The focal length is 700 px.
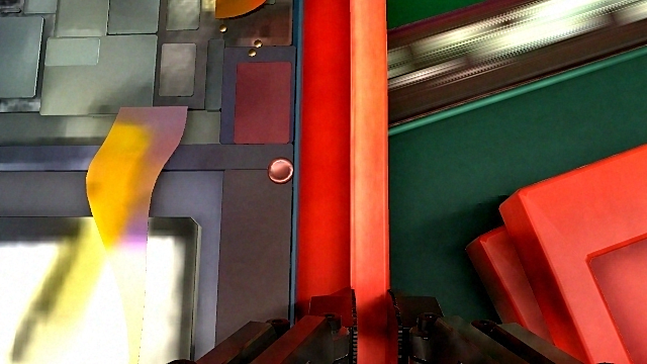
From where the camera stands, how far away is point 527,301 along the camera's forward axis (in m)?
0.239

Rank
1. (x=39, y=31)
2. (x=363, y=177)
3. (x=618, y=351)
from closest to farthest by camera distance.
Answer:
(x=618, y=351)
(x=363, y=177)
(x=39, y=31)

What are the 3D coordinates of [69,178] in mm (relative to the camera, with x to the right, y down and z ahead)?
(-94, -1, 257)

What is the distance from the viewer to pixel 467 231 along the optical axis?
0.901 feet

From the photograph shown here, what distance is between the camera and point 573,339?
0.701 ft

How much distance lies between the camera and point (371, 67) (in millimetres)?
242

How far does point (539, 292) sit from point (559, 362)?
99 millimetres

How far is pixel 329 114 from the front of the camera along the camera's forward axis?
0.844 ft

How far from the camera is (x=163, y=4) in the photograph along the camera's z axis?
26.7 centimetres

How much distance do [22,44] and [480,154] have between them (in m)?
0.184

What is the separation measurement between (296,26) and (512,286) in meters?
0.122

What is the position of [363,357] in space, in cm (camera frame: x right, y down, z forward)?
(1.3, 5.5, 22.1)

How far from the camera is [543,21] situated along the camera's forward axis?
28.9 cm

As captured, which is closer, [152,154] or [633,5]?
[152,154]

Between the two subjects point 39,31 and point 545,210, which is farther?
point 39,31

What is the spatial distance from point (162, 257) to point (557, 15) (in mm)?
186

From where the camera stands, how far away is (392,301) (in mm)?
201
